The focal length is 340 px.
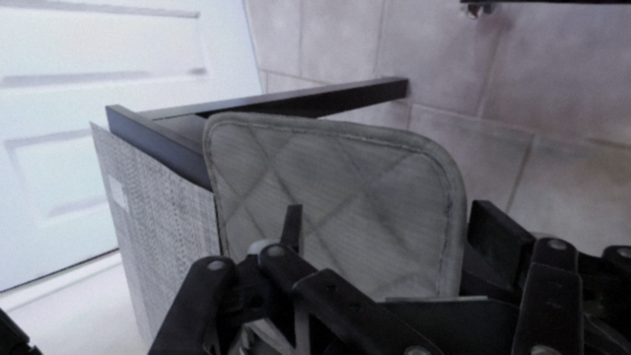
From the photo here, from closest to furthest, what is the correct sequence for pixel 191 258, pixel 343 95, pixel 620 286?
pixel 620 286 < pixel 191 258 < pixel 343 95

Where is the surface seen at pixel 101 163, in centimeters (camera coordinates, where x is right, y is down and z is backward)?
(-33.2, -2.2, -52.7)

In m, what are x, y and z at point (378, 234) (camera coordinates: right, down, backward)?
(0.034, 0.031, -0.186)

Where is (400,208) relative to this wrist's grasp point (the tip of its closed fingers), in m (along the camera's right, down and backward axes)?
(0.010, -0.001, -0.003)

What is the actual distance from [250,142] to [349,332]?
17.8 centimetres

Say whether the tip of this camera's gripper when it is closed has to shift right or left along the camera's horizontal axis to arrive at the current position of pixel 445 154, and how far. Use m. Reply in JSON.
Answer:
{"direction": "right", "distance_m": 0.024}

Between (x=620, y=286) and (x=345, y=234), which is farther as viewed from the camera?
(x=345, y=234)

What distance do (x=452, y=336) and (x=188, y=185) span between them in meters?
0.30

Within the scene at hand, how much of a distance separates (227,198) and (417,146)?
17.3cm

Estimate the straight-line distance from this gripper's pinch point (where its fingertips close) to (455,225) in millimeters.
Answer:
34

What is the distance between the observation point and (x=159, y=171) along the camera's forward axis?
0.38 meters

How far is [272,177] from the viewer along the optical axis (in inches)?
9.13

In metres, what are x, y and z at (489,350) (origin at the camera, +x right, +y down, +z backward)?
(0.039, 0.039, -0.076)

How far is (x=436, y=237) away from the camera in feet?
0.54

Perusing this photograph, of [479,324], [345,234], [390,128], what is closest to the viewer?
[479,324]

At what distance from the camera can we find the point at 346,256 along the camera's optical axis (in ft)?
0.68

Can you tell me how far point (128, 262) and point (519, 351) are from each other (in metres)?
0.65

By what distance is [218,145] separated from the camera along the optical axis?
0.26 meters

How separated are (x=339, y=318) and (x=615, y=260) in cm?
9.0

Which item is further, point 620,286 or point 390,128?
point 390,128

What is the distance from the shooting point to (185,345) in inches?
3.04

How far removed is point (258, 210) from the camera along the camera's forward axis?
0.25m

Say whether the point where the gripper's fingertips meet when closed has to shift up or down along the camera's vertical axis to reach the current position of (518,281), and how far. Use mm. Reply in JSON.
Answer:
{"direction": "down", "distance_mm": 21}

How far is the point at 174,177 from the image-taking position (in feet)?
1.17

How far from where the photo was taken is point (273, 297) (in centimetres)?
11.1

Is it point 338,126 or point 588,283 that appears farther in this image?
point 338,126

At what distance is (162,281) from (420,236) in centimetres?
43.7
